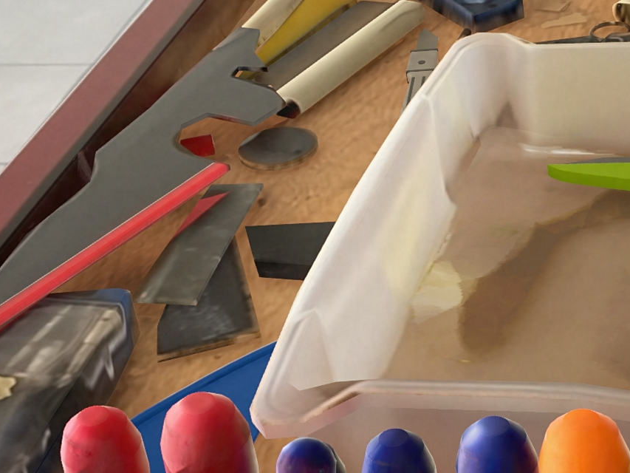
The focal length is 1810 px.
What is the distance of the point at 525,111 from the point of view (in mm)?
940

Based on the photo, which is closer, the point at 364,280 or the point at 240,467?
the point at 240,467

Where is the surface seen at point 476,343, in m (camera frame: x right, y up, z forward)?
(0.071, -0.047, 0.798)

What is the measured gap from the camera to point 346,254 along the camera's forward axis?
0.759 metres

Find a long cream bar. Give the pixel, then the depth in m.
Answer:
(347, 49), 1.050 m

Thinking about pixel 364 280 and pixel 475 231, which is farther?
pixel 475 231

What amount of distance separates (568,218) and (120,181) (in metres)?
0.227

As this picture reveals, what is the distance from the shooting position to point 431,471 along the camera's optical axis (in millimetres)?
597

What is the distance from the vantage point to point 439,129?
89.6 centimetres

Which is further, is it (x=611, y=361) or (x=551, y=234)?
(x=551, y=234)

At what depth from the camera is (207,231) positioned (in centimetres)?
90.5

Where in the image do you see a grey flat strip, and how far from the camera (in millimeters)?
(205, 245), 894 millimeters

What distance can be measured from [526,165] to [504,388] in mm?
299

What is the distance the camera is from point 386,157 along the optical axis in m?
0.833

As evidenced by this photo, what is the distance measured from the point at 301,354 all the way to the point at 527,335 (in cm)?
14.2

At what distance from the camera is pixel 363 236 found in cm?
78.0

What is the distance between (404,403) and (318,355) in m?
0.071

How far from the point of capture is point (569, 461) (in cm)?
56.2

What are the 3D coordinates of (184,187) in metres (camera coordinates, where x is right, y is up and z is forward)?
(-0.066, 0.025, 0.912)
